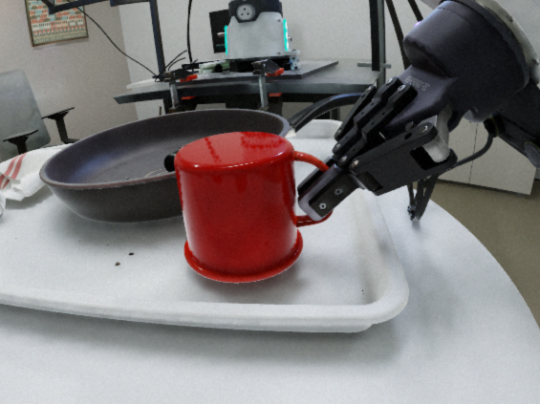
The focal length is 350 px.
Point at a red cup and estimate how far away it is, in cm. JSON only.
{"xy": [231, 206], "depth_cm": 20.7}
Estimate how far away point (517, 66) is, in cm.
14.3
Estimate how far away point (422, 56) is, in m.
0.172
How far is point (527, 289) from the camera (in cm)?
116.4
